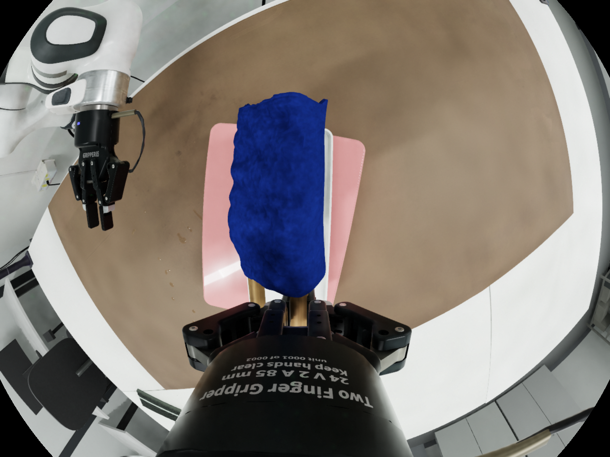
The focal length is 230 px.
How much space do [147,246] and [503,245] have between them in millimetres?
871

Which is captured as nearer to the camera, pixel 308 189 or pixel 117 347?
pixel 308 189

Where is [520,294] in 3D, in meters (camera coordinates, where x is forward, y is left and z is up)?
(0.483, -0.659, -0.202)

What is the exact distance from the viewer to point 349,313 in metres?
0.14

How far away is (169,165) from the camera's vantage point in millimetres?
415

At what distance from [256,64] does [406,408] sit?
1.09 meters

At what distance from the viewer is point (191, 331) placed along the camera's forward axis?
4.34 inches

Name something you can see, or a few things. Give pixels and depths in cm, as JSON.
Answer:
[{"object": "dark ribbed slab", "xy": [163, 411], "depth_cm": 67.4}, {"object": "blue towel", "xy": [278, 254], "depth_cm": 15.4}]

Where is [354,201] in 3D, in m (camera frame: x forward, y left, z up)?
(0.325, -0.070, 0.038)

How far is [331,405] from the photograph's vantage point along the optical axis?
4.2 cm

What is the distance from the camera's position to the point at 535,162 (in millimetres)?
381

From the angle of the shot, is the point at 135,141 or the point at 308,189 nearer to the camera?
the point at 308,189

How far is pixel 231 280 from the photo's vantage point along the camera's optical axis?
1.201 ft

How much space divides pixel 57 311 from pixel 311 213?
1.28m

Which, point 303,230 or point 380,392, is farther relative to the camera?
point 303,230

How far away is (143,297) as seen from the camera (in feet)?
1.67

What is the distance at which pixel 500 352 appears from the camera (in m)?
0.55

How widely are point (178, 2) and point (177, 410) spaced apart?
5.544 feet
